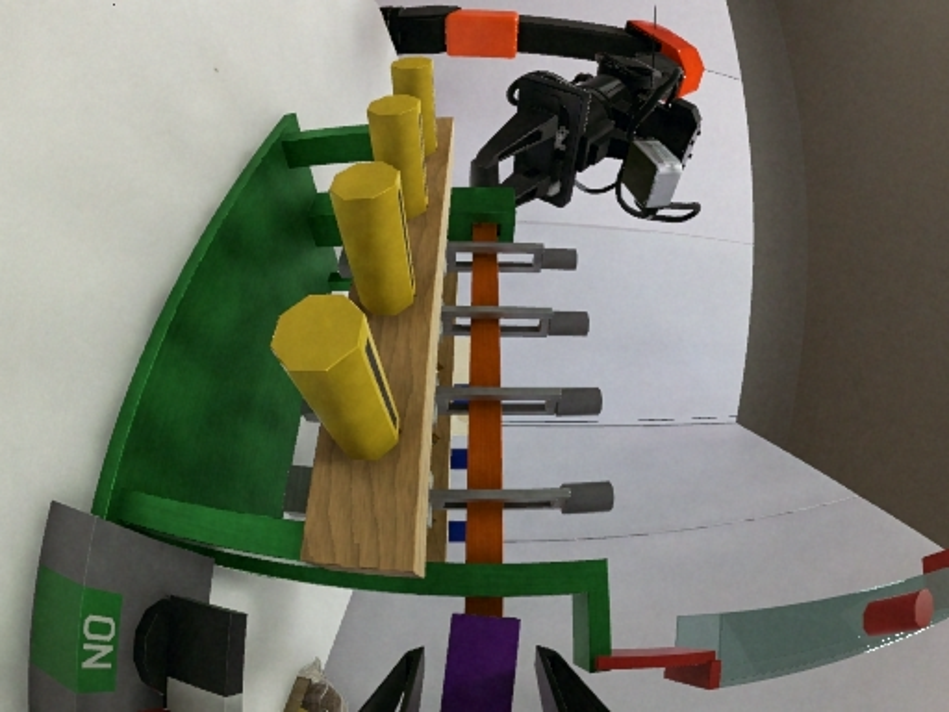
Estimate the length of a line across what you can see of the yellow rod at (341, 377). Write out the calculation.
Actual span ≈ 1.6 cm
Endpoints: (307, 402), (377, 353)
Span in the image = √((377 - 307)² + (402 - 353)²) = 85 px
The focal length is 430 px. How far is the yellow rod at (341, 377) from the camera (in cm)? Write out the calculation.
Distance = focal length × actual span / span in the image = 430 × 1.6 / 85 = 8.1 cm
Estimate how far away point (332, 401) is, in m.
0.07
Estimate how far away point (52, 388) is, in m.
0.07
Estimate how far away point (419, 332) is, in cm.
12.0
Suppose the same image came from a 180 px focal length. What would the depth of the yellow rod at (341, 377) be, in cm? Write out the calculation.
Distance = focal length × actual span / span in the image = 180 × 1.6 / 85 = 3.4 cm
